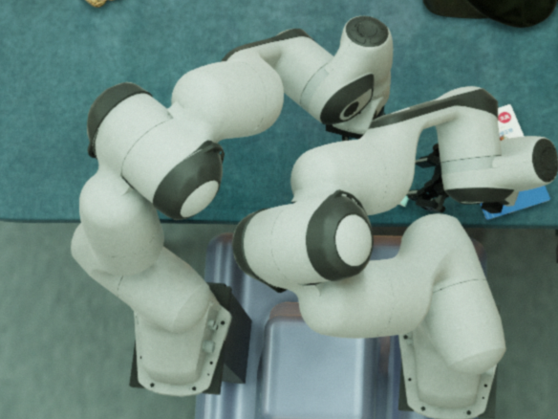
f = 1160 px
* **estimated depth of the spot at (x=91, y=383):** 2.92 m
* **lens-to-spot at (x=314, y=34) distance:** 2.33 m
* **less depth (the spot at (x=4, y=96) vs the spot at (x=314, y=152)):** the spot at (x=314, y=152)
* **distance from the spot at (x=314, y=34) to the spot at (x=208, y=68):** 0.78 m
* **sensor-to-spot at (x=208, y=68) distance:** 1.59 m
* **distance between the spot at (x=456, y=156) and the spot at (x=4, y=96):** 1.04 m
* **depth reading for the spot at (x=180, y=342):** 2.06 m
